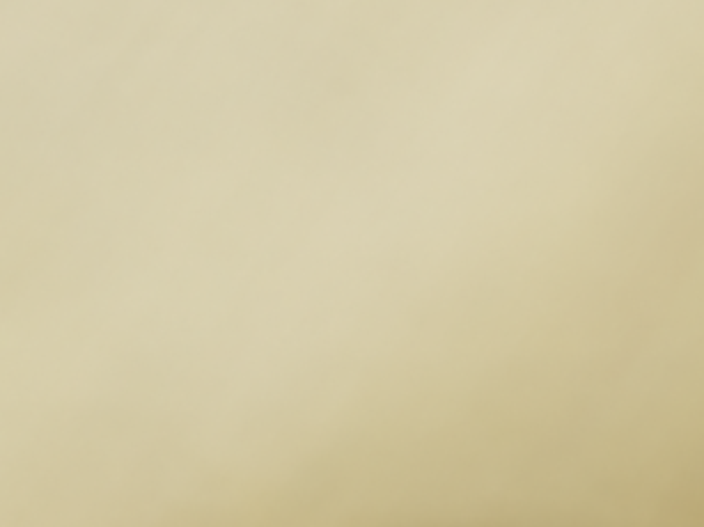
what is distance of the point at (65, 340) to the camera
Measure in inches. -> About 4 inches from the camera.
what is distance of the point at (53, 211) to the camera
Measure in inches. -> About 4 inches from the camera.
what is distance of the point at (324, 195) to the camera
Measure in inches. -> About 4 inches from the camera.
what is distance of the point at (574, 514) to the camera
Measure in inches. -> About 4 inches from the camera.
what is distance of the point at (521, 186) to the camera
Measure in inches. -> About 4 inches from the camera.
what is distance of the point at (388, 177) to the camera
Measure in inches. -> About 4 inches from the camera.
